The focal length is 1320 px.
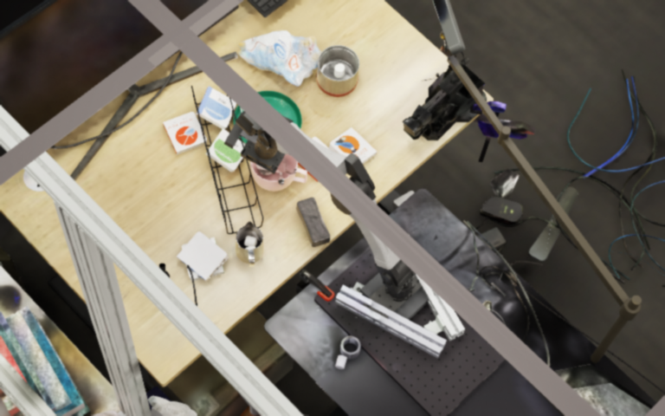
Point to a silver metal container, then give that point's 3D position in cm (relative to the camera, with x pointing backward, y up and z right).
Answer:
[351,72], at (-365.3, 37.5, 5.2)

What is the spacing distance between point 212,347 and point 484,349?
4.725 ft

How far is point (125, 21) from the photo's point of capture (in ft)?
11.127

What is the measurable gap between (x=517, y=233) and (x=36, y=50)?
178.5 cm

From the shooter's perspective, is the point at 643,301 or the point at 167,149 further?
the point at 643,301

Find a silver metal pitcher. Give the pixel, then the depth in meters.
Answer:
(257, 255), 3.384 meters

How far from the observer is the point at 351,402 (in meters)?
3.318

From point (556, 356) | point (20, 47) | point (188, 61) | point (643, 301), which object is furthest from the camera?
point (643, 301)

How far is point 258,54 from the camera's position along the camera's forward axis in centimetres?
362.0

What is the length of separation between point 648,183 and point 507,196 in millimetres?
485

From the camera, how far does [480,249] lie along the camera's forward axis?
3.513 m

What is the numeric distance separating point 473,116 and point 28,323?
4.302ft

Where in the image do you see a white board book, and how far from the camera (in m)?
(180,136), 3.550 m

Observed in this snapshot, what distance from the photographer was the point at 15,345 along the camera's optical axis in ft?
10.719

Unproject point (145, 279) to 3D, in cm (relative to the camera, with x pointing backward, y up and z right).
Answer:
(-210.8, -11.4, -29.9)

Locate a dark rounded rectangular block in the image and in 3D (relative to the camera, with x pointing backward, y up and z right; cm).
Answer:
(315, 237), at (-342.7, -7.8, -4.4)

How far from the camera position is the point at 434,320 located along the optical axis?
3407mm

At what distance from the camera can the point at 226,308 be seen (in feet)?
11.030

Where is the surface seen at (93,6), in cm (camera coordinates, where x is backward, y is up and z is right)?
(-327.6, 50.0, -59.4)

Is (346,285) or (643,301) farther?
(643,301)

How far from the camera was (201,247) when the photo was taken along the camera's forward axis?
3.385m
